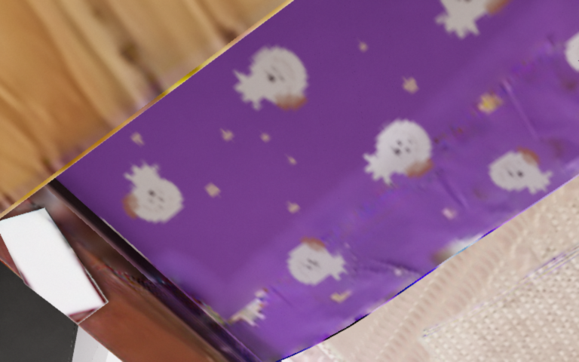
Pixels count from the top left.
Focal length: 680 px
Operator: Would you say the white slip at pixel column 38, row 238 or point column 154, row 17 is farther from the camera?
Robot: The white slip at pixel column 38, row 238.
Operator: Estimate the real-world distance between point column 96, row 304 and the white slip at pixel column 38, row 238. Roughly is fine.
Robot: Roughly 3 in.
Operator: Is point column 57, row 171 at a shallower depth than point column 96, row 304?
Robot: Yes.
